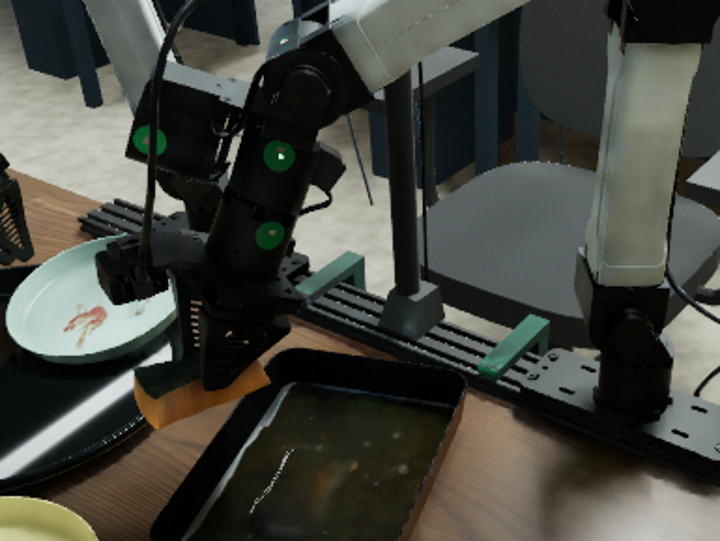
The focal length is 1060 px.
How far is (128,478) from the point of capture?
0.918 m

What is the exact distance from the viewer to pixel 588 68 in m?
1.848

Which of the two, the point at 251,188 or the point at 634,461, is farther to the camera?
the point at 634,461

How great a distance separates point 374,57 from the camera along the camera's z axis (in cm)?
71.8

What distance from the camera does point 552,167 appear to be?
1.970 metres

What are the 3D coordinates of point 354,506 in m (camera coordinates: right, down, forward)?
(-0.003, 0.191, 0.854)

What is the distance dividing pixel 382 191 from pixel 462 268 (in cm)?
132.7

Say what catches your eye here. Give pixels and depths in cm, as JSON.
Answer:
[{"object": "black rectangular tray", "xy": [305, 455], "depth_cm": 91.1}]

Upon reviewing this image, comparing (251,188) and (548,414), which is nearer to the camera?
(251,188)

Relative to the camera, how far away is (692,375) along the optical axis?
2173 millimetres

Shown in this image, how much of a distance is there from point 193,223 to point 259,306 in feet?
1.289

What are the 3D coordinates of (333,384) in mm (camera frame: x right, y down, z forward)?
(-22, 107, 992)

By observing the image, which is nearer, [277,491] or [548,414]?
[277,491]

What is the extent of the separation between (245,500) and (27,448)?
0.708 feet

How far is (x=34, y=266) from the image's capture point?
46.80 inches

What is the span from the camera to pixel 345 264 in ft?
3.754

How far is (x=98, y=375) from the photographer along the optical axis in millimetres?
1045

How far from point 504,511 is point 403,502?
0.083m
